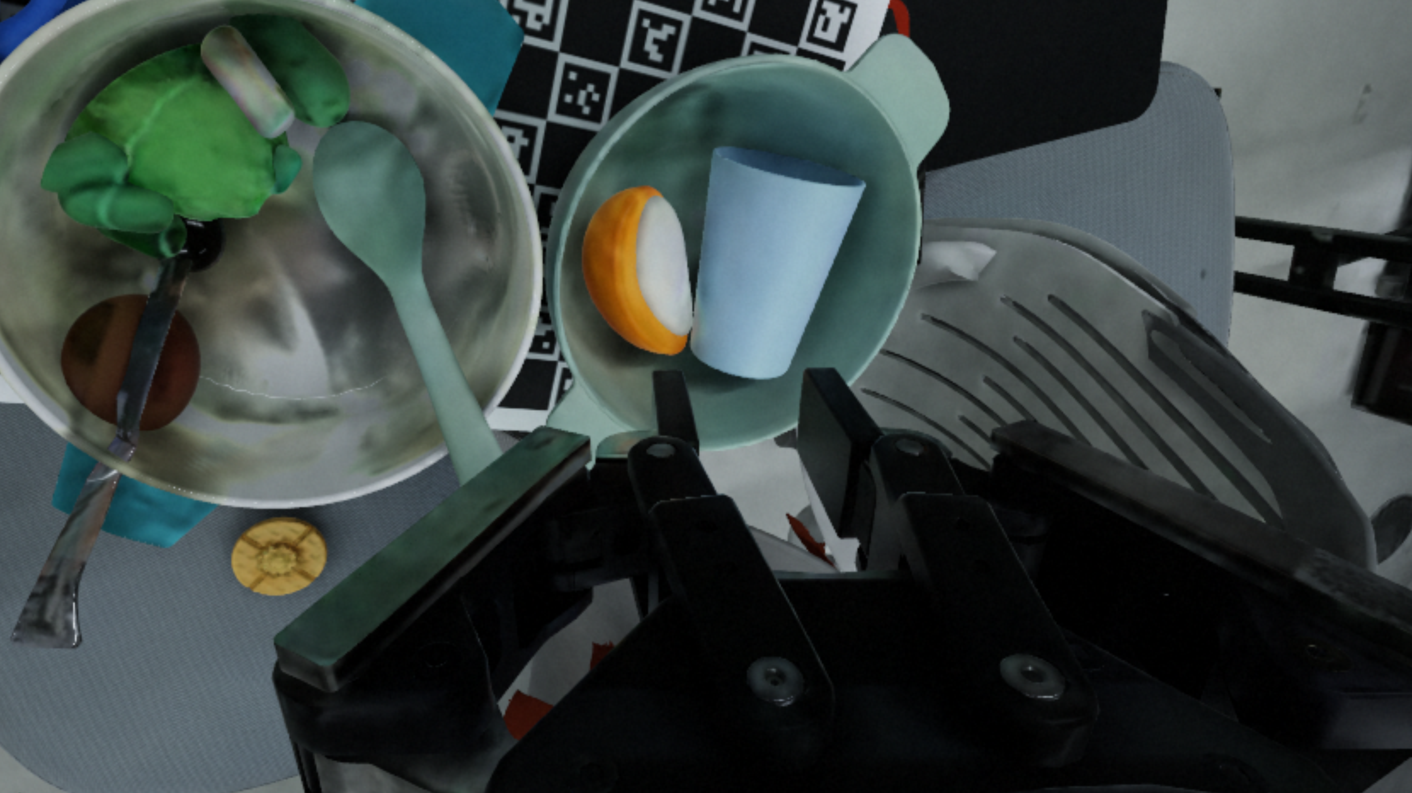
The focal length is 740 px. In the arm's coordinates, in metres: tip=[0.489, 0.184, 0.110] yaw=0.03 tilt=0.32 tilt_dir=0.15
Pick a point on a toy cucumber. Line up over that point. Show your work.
Toy cucumber: at (278, 63)
Where the gripper would land: (640, 327)
Gap right in the picture ~ -0.096 m
Gap up in the picture ~ 0.077 m
Picture right, in the arm's axes = (cos(yaw), sin(yaw)) = (cos(0.03), sin(0.03)) = (1.000, 0.030)
Picture up, in the arm's axes = (-sin(yaw), cos(yaw)) = (-0.030, 1.000)
Move = gap right * picture right + gap up * picture up = -0.096 * (1.000, 0.030) + 0.077 * (-0.030, 1.000) = (-0.098, 0.074) m
New position = tip + move = (0.489, 0.184) + (-0.098, 0.074) = (0.391, 0.258) m
Distance to move = sqrt((-0.098)**2 + 0.074**2) = 0.123 m
Lined up to begin with (within 0.02 m)? 0.123 >= 0.02, so no
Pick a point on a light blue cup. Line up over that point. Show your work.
Light blue cup: at (751, 198)
Where the gripper would land: (640, 327)
Gap right in the picture ~ 0.030 m
Gap up in the picture ~ 0.040 m
Picture right, in the arm's axes = (cos(yaw), sin(yaw)) = (cos(0.03), sin(0.03)) = (1.000, 0.030)
Picture up, in the arm's axes = (-sin(yaw), cos(yaw)) = (-0.030, 1.000)
Move = gap right * picture right + gap up * picture up = 0.030 * (1.000, 0.030) + 0.040 * (-0.030, 1.000) = (0.029, 0.041) m
New position = tip + move = (0.489, 0.184) + (0.029, 0.041) = (0.518, 0.225) m
Distance to move = sqrt(0.029**2 + 0.041**2) = 0.050 m
Lined up to begin with (within 0.02 m)? 0.050 >= 0.02, so no
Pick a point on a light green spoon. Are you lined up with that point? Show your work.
Light green spoon: at (368, 160)
Where the gripper would land: (640, 327)
Gap right in the picture ~ -0.076 m
Gap up in the picture ~ 0.051 m
Picture right, in the arm's axes = (cos(yaw), sin(yaw)) = (cos(0.03), sin(0.03)) = (1.000, 0.030)
Picture up, in the arm's axes = (-sin(yaw), cos(yaw)) = (-0.030, 1.000)
Move = gap right * picture right + gap up * picture up = -0.076 * (1.000, 0.030) + 0.051 * (-0.030, 1.000) = (-0.078, 0.049) m
New position = tip + move = (0.489, 0.184) + (-0.078, 0.049) = (0.411, 0.233) m
Distance to move = sqrt((-0.078)**2 + 0.049**2) = 0.092 m
Lined up (within 0.02 m)? 0.092 >= 0.02, so no
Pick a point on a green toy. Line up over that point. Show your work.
Green toy: at (204, 159)
Where the gripper would land: (640, 327)
Gap right in the picture ~ -0.113 m
Gap up in the picture ~ 0.054 m
Picture right, in the arm's axes = (cos(yaw), sin(yaw)) = (cos(0.03), sin(0.03)) = (1.000, 0.030)
Picture up, in the arm's axes = (-sin(yaw), cos(yaw)) = (-0.030, 1.000)
Move = gap right * picture right + gap up * picture up = -0.113 * (1.000, 0.030) + 0.054 * (-0.030, 1.000) = (-0.115, 0.051) m
New position = tip + move = (0.489, 0.184) + (-0.115, 0.051) = (0.374, 0.235) m
Distance to move = sqrt((-0.115)**2 + 0.051**2) = 0.126 m
Lined up to begin with (within 0.02 m)? 0.126 >= 0.02, so no
